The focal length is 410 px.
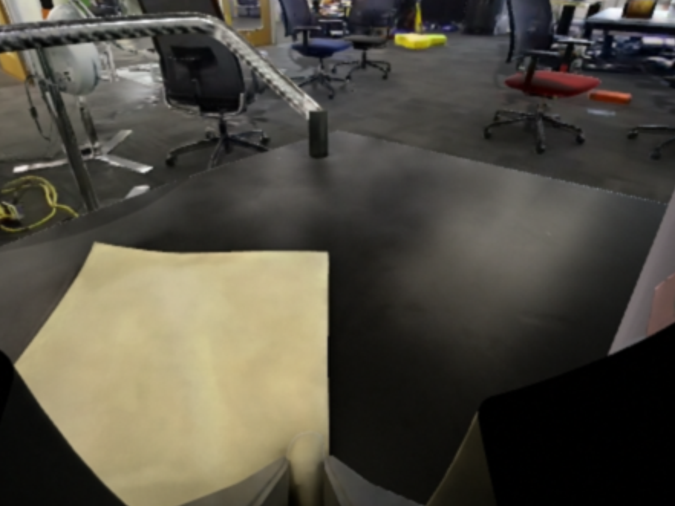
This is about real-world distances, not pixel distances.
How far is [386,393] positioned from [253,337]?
0.166 feet

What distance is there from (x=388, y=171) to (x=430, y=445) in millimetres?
185

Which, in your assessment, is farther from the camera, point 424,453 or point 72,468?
point 424,453

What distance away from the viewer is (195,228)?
0.212 m

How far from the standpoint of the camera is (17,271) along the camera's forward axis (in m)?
0.180

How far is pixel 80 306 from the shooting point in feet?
0.519

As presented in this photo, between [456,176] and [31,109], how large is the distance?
186.0 centimetres

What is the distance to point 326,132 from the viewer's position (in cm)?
28.2

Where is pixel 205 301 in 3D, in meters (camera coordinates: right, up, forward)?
(-0.053, -0.020, 0.164)

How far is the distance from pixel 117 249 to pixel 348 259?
10.5cm

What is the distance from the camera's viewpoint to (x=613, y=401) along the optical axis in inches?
0.65

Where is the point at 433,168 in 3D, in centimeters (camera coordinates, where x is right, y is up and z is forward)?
(6.3, 5.6, 27.6)

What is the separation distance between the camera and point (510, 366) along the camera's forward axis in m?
0.146

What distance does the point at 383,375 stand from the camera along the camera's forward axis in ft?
0.463

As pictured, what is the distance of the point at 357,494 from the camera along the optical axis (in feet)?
0.203

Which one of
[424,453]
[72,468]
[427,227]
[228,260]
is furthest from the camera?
[427,227]

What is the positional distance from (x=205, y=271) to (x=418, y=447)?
0.110 m

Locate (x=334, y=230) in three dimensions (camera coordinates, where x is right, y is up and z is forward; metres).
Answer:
(-0.002, 0.012, 0.213)

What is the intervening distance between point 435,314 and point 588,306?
0.062m

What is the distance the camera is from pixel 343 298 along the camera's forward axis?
0.562ft

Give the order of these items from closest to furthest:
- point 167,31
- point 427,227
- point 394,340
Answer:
point 394,340, point 427,227, point 167,31

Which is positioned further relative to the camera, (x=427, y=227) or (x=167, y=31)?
(x=167, y=31)

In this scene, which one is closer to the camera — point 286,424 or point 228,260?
point 286,424
